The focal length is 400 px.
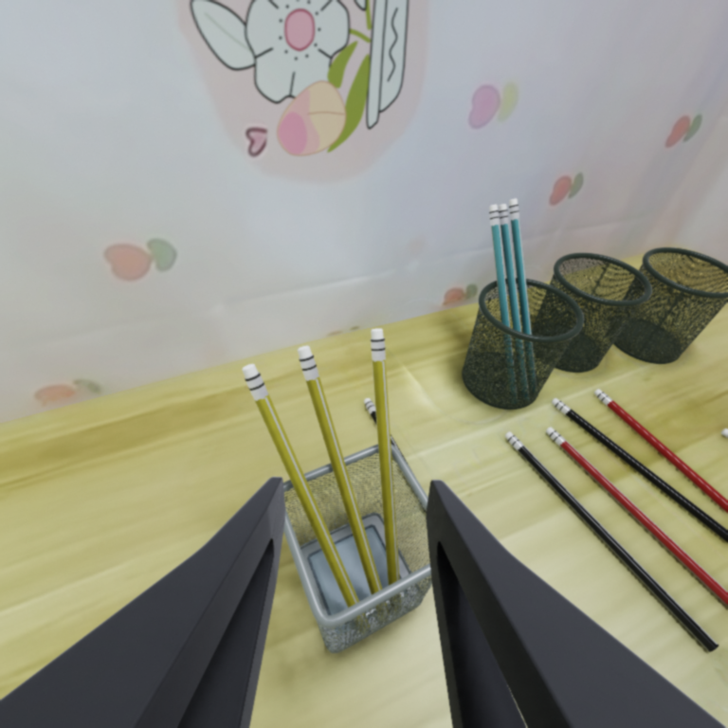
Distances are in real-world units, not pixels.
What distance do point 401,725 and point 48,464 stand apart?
321 millimetres

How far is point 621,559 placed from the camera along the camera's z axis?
0.29 m

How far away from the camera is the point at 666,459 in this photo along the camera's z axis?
0.35m

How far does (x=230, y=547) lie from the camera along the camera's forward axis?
0.229 ft

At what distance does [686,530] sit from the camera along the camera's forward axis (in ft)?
1.00

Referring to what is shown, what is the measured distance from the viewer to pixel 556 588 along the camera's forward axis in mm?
274

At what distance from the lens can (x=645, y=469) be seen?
0.33m

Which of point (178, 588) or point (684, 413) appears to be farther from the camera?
point (684, 413)

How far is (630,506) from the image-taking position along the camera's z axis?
31.1 centimetres

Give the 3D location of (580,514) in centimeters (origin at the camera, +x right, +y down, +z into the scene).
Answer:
(16.8, 11.7, 30.7)

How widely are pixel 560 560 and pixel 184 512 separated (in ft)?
0.92

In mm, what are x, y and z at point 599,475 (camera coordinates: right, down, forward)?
(196, 92, 329)

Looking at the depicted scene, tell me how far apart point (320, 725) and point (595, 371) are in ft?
1.29

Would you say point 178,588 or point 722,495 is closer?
point 178,588

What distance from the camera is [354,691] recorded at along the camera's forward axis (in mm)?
231

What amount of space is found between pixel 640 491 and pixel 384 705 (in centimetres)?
25.6

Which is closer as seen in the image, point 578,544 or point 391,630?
point 391,630

